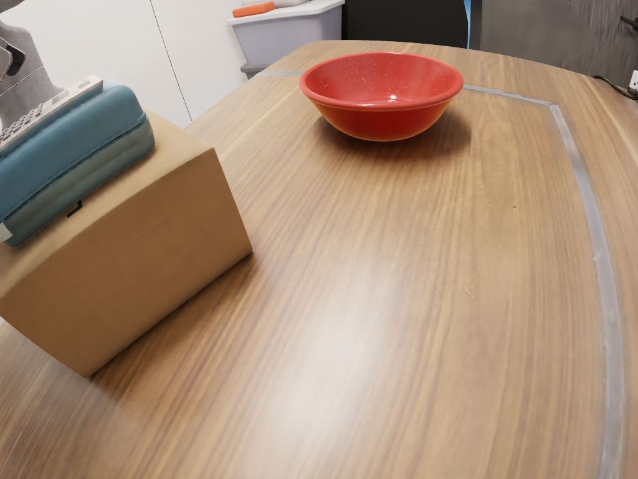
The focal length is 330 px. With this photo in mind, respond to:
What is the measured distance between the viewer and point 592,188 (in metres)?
0.22

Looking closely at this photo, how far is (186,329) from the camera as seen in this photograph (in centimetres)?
19.0

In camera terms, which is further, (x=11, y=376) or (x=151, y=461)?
(x=11, y=376)

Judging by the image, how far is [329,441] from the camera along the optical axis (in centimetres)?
13.7

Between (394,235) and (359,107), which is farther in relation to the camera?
(359,107)

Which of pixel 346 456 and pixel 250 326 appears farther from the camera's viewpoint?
pixel 250 326

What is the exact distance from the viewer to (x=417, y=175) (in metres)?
0.26

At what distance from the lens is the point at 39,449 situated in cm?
13.1

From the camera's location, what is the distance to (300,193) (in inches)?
10.35

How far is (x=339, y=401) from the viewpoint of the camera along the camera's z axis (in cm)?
15.0

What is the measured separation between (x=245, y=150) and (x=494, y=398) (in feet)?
0.99

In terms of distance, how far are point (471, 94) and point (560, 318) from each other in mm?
312

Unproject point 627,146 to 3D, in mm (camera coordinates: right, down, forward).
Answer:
(371, -112, 261)

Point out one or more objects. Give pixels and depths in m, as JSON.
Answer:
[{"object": "white calculator", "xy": [7, 140], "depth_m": 0.113}, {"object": "red bowl", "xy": [396, 95], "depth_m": 0.351}, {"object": "brown cardboard box", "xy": [172, 226], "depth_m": 0.170}]

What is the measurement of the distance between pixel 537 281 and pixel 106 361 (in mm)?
283

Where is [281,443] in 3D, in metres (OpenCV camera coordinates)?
(-0.018, 0.099, 0.138)

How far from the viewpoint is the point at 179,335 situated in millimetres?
187

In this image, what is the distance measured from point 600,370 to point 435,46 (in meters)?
0.59
